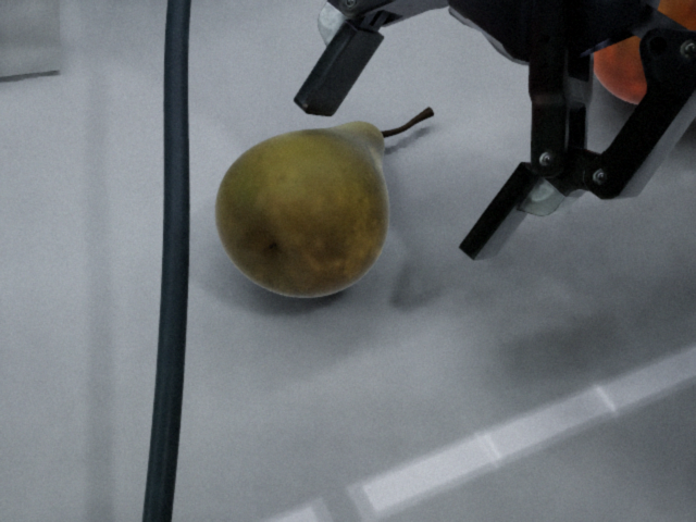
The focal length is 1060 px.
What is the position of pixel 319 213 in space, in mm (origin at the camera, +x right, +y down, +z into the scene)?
(-10, -17, 376)

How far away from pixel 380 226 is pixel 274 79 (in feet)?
0.49

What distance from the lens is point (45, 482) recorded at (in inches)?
14.56

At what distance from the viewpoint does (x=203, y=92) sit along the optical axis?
1.666 feet

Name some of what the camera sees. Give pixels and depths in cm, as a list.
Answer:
- green pear [322,239]: 37.8 cm

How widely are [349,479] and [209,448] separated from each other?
51mm

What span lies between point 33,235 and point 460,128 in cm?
19.6

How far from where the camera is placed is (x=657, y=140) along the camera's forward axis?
33.5cm

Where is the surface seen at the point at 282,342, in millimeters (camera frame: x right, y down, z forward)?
(-25, 31, 410)

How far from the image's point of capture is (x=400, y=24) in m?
0.54

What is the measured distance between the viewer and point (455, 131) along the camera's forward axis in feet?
1.61

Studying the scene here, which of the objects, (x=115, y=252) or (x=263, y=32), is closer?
(x=115, y=252)

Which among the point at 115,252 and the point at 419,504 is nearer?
the point at 419,504

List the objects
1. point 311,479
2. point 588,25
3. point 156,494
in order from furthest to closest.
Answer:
point 311,479
point 588,25
point 156,494

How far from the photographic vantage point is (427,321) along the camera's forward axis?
1.367 ft

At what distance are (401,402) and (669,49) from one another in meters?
0.15

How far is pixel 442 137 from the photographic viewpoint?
48.7 cm

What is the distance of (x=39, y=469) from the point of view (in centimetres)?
37.3
